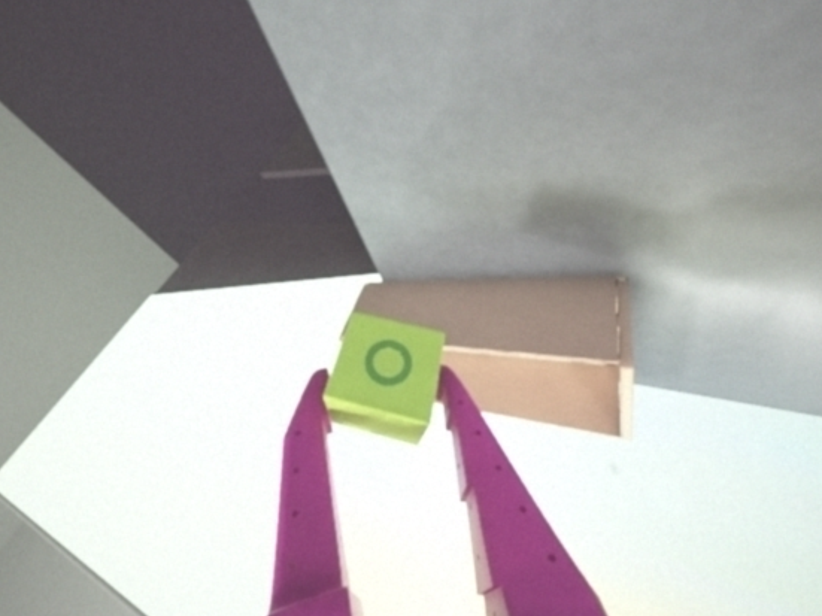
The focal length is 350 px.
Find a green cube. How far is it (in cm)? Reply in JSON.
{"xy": [396, 361], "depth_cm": 10.5}
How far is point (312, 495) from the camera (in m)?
0.087
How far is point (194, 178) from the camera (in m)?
1.520
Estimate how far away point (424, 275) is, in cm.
23.6
